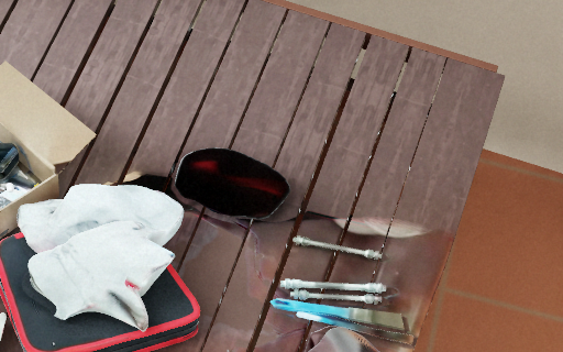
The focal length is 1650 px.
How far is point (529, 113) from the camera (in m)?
3.428
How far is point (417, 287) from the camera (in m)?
2.535
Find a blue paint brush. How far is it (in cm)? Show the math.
Position in the image: (370, 318)
Edges: (270, 303), (402, 322)
Size in pixels = √((402 - 270)² + (322 - 303)²) = 133 px
Physical size ≈ 20.1 cm
Distance = focal length × physical size / size in pixels = 1650 × 20.1 / 133 = 249.4 cm
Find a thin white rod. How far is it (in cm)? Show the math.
Position in the image: (363, 287)
Edges: (281, 283), (385, 288)
Size in pixels = √((385 - 281)² + (288 - 283)²) = 104 px
Physical size ≈ 15.9 cm
Distance = focal length × physical size / size in pixels = 1650 × 15.9 / 104 = 252.3 cm
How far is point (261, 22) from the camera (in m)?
2.796
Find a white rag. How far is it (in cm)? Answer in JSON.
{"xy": [96, 229], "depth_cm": 235.6}
